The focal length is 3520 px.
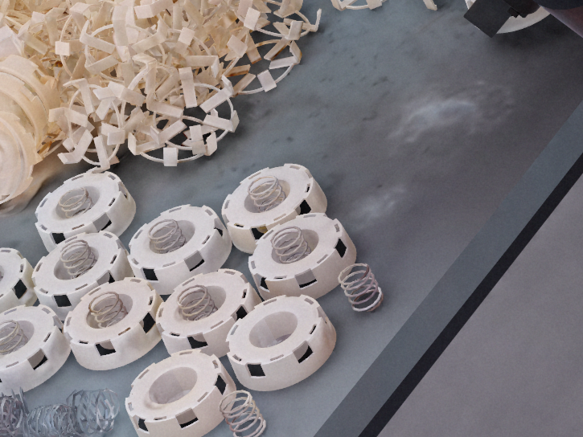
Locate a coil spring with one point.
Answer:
(223,412)

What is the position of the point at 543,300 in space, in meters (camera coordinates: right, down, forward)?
(0.230, 0.075, 3.216)

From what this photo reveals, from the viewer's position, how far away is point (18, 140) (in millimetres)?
2371

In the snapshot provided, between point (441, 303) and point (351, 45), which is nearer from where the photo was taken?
point (441, 303)

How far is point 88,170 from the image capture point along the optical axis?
2.356 meters

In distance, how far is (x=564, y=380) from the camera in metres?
3.114

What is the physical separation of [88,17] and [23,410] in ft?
1.226

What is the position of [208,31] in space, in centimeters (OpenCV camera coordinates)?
(-5.7, -12.9, 243.3)

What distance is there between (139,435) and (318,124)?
29.4cm

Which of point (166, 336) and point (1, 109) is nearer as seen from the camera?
point (166, 336)

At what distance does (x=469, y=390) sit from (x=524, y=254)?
0.183m

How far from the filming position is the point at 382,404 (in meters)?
2.113

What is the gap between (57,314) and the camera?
226.6 centimetres

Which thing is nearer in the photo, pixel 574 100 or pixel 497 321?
pixel 574 100

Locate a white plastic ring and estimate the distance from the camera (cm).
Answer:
(274, 330), 215.2 cm

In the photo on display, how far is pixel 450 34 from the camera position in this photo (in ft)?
7.696

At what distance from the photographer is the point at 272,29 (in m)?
2.442

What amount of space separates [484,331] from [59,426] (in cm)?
111.6

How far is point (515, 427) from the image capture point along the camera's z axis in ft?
10.141
